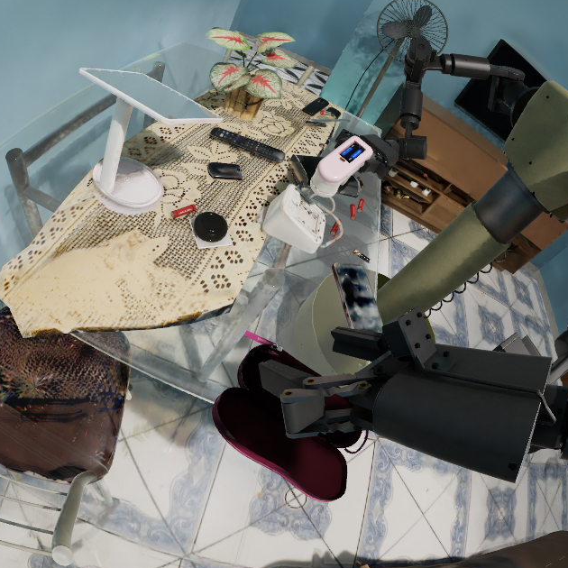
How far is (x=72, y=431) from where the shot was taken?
55.9 cm

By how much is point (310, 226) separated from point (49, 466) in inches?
29.67

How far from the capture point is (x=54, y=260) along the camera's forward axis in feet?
1.449

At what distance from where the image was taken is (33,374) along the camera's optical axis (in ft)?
1.897

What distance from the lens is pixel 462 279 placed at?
0.816 meters

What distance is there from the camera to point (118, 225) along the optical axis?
20.73 inches

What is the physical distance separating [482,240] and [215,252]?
2.042 ft

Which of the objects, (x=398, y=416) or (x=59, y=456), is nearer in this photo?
(x=398, y=416)

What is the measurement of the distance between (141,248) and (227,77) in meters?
0.481

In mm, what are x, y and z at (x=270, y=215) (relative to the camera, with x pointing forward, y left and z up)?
(630, 25, 131)

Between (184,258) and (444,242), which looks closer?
(184,258)

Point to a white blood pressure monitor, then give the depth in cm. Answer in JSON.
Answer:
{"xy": [295, 223], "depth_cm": 61.0}

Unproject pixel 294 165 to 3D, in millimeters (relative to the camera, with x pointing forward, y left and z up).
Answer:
(813, -26, 302)

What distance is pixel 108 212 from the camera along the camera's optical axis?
0.532 metres

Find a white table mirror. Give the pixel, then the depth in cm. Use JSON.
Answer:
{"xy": [168, 103], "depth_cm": 43.8}

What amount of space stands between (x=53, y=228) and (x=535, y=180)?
3.028 ft

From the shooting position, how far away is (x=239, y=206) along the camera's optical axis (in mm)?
664

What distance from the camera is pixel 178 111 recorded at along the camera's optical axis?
0.431 m

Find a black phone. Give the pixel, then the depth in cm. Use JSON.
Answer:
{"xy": [362, 296], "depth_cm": 64.8}

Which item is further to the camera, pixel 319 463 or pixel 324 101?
pixel 324 101

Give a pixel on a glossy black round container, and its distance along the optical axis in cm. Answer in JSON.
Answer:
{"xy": [205, 227], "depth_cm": 56.4}

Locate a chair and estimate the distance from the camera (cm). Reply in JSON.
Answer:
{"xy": [24, 420], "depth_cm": 51.9}
